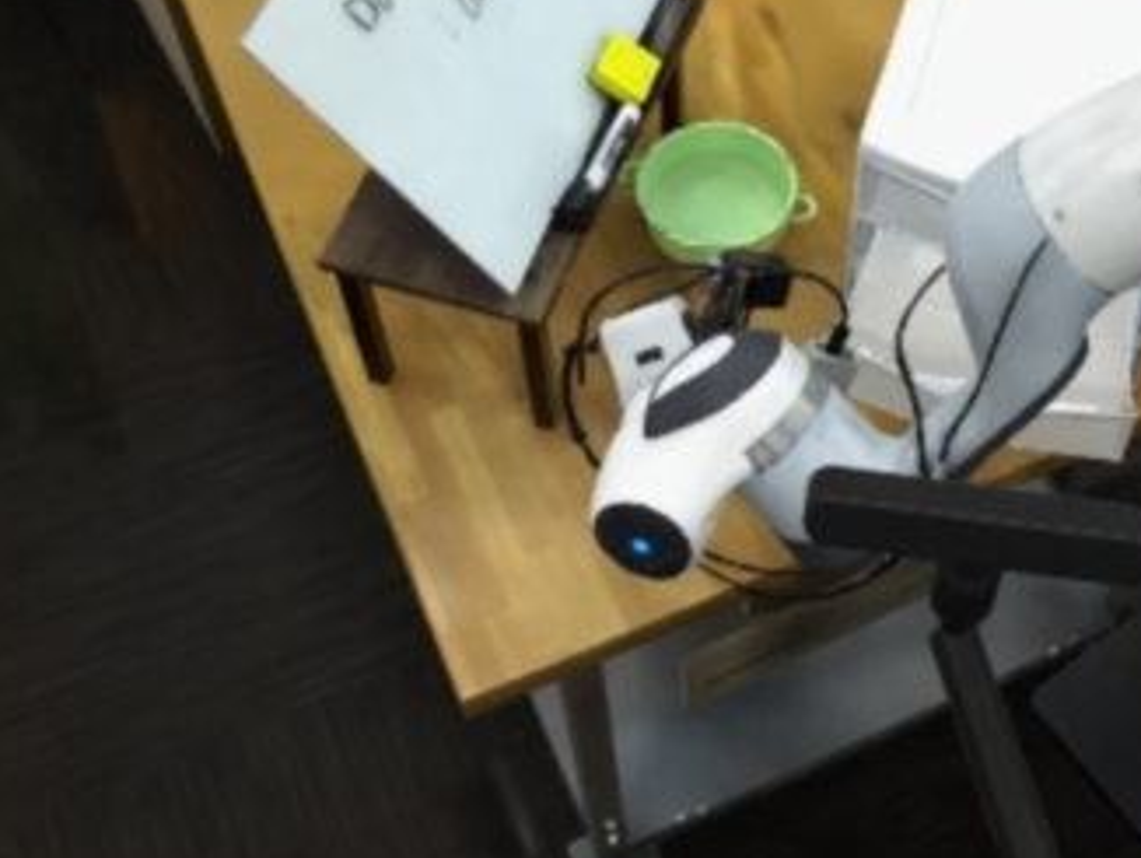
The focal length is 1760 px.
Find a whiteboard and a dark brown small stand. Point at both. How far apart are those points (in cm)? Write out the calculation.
Whiteboard: at (467, 96), depth ~ 142.8 cm
Dark brown small stand: at (400, 232), depth ~ 147.9 cm
Difference across the image ~ 12.6 cm
Depth difference = 147.9 - 142.8 = 5.1 cm
Straight-line distance = sqrt(difference across the image**2 + depth difference**2) = sqrt(12.6**2 + 5.1**2) = 13.6 cm
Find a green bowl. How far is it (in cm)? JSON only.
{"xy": [701, 173], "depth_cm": 176.7}
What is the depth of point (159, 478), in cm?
238.1
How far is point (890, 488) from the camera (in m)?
0.876
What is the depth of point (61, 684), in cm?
221.4
